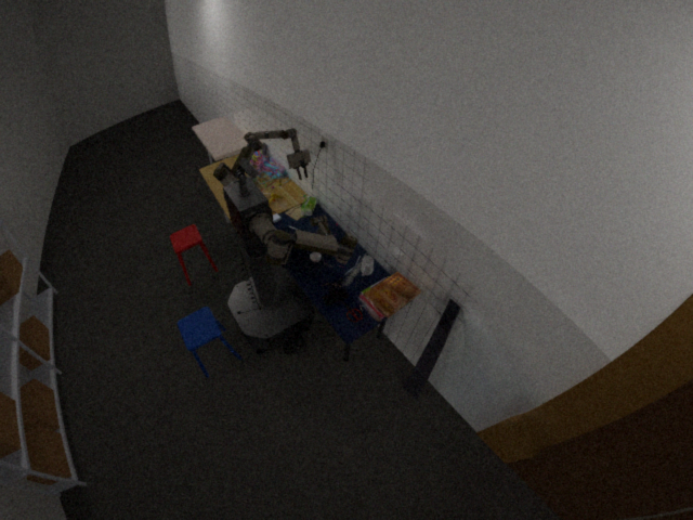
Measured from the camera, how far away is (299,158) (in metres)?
1.793

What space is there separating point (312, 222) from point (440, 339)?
1.067 m

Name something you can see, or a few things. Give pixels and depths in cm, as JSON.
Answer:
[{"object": "dark slat", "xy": [421, 374], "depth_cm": 201.1}, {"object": "stool", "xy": [207, 330], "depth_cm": 196.9}]

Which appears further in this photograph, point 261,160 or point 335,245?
point 261,160

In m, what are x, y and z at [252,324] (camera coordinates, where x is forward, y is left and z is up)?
(2.131, 0.694, -0.478)

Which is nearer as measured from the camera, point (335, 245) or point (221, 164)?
point (335, 245)

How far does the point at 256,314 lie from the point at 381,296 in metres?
1.000

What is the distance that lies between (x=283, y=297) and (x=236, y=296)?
15.02 inches

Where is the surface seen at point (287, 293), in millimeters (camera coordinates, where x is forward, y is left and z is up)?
(2337, 465, -260)

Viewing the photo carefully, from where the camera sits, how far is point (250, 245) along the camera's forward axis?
5.298 feet

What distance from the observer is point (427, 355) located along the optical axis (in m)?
1.911

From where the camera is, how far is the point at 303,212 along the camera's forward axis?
2.380 meters

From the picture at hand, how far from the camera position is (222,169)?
1700 mm

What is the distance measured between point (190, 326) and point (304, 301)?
2.961 ft

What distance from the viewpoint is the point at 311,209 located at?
7.741 ft

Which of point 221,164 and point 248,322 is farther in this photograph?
point 248,322

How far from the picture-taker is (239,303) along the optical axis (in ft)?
7.349

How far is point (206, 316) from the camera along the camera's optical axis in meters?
2.044
